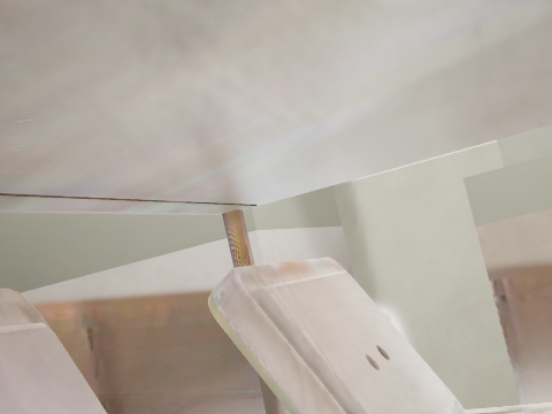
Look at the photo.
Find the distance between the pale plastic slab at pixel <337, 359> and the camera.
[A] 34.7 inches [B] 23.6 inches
B
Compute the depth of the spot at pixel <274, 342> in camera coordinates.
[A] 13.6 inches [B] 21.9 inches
B
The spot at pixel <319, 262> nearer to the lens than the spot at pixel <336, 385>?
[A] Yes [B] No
B
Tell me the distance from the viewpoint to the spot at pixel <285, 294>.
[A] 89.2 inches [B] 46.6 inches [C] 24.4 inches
C
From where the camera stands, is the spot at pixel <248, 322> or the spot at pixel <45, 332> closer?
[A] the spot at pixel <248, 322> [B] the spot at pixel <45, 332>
B
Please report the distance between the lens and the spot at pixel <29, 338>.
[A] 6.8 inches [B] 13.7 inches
B
